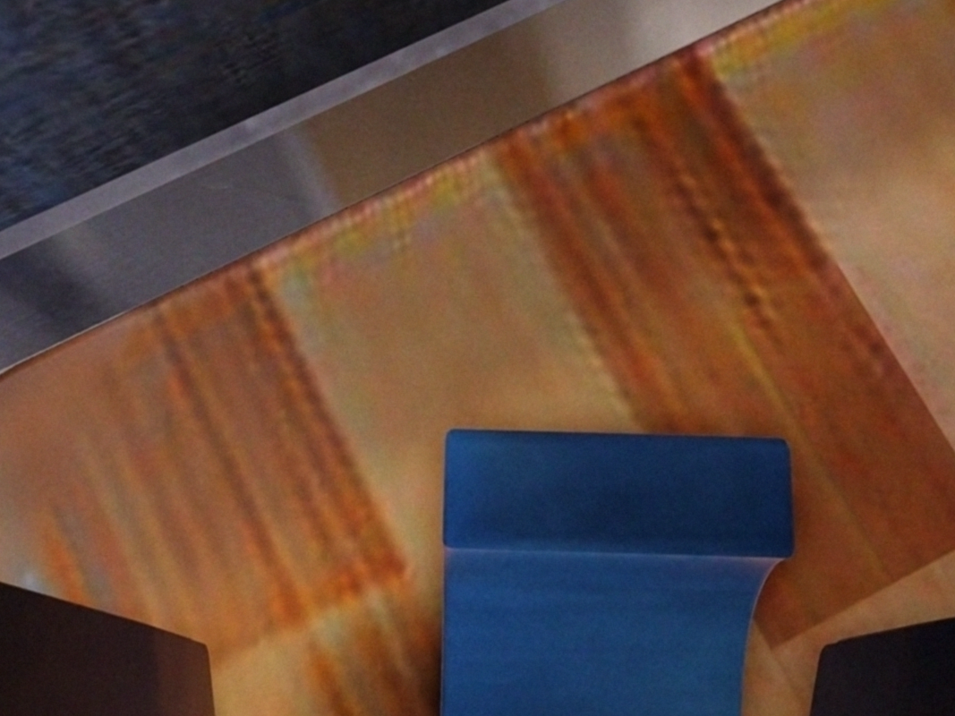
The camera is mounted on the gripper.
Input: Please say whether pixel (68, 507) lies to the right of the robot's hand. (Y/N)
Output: N
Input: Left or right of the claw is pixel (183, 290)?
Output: left
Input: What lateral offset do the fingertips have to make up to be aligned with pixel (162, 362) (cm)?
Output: left by 4.0
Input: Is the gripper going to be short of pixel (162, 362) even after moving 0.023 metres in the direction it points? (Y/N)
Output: Y
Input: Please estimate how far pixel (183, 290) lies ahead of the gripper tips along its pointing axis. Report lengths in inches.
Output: 1.5
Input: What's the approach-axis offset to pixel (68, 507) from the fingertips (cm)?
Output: 2.5
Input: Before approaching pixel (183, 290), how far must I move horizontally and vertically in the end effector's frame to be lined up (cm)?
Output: left by 3.8, up by 2.6
